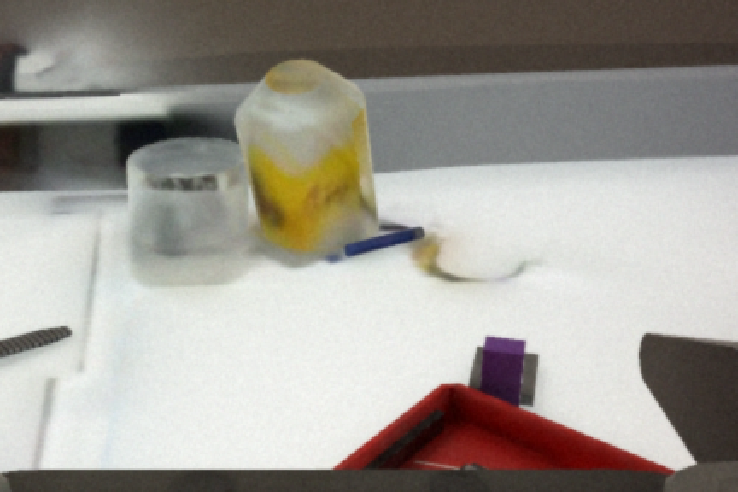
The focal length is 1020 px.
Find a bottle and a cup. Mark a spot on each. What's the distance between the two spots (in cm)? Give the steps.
Bottle: pixel (277, 140), depth: about 51.4 cm
Cup: pixel (190, 195), depth: about 54.2 cm
Difference across the image: about 5.4 cm
Depth difference = 54.2 - 51.4 = 2.8 cm
Straight-line distance = sqrt(difference across the image^2 + depth difference^2) = sqrt(5.4^2 + 2.8^2) = 6.1 cm
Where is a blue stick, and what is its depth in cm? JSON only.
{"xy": [393, 238], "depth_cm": 55.5}
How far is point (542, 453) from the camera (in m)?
0.385
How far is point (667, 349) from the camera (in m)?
0.150
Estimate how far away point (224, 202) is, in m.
0.553
